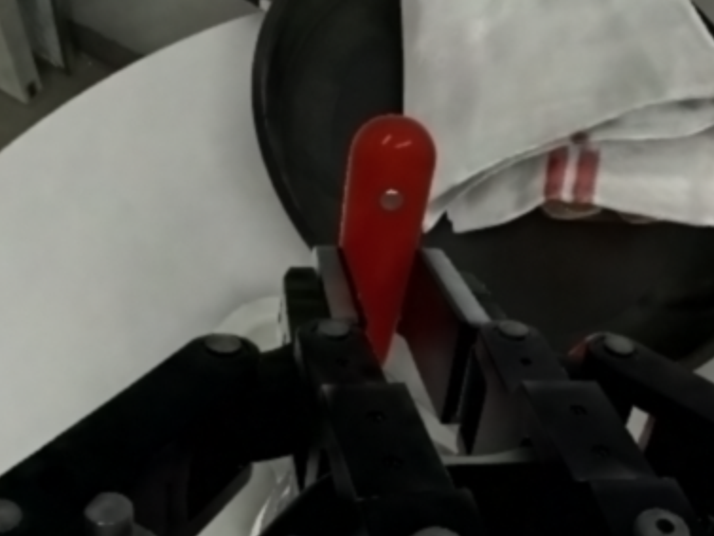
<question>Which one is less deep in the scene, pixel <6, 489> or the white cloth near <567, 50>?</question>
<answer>pixel <6, 489></answer>
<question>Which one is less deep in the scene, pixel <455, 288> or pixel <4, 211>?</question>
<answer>pixel <455, 288></answer>
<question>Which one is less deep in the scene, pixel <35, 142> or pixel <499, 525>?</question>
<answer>pixel <499, 525></answer>
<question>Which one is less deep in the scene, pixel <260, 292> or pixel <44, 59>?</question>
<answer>pixel <260, 292></answer>
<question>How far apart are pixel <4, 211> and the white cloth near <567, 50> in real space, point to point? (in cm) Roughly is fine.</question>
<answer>31cm</answer>
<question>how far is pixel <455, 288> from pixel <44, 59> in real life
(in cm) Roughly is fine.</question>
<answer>129cm</answer>
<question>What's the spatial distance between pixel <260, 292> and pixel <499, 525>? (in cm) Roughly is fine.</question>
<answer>29cm</answer>
